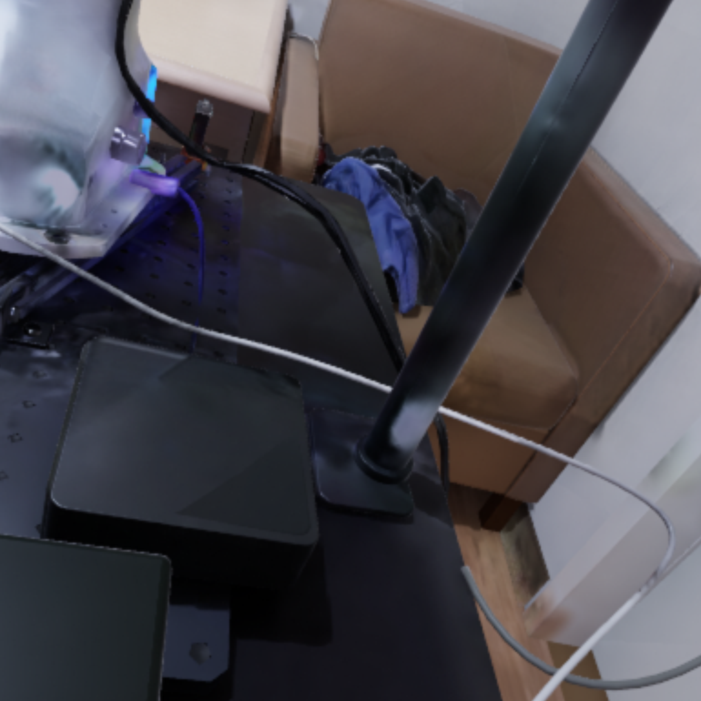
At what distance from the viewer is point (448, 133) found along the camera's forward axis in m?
1.52

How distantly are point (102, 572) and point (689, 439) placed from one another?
1034mm

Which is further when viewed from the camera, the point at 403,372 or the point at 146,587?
the point at 403,372

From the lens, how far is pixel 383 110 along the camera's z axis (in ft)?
4.87

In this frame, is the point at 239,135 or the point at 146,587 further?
the point at 239,135

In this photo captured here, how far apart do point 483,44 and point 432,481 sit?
1303mm

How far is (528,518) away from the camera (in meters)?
1.43

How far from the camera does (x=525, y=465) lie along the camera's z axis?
4.496 ft

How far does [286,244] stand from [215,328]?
0.603 feet

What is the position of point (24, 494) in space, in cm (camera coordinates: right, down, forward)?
(-15.5, 6.8, 30.1)

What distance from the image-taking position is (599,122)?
294 mm

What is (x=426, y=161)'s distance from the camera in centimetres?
154.1

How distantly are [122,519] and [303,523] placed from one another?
80 millimetres

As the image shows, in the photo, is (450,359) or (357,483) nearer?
(450,359)

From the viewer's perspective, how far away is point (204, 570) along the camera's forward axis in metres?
0.29

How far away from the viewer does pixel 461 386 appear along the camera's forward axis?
1.20 meters

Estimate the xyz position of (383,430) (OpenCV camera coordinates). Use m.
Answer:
(0.017, 0.047, 0.394)
